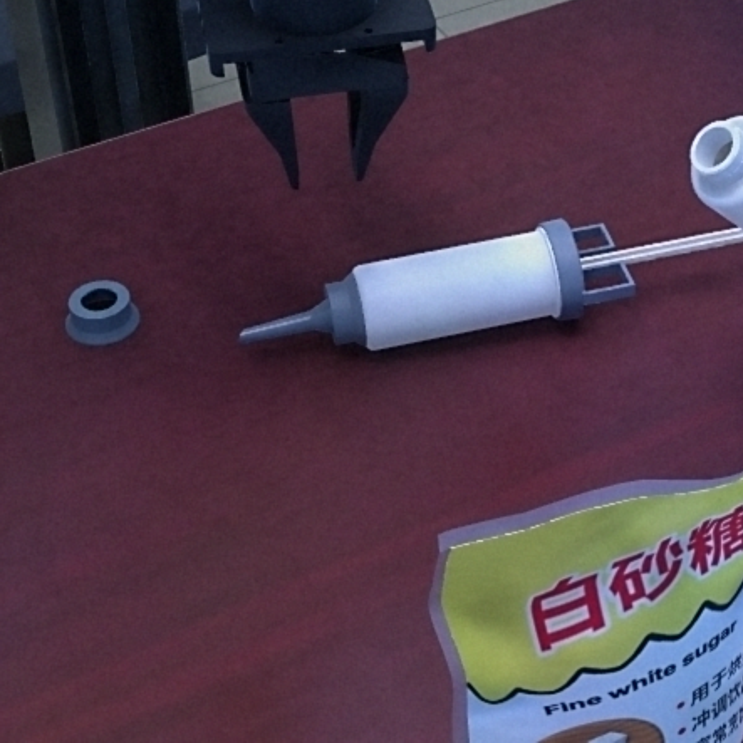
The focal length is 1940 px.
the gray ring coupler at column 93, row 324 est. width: 36 mm
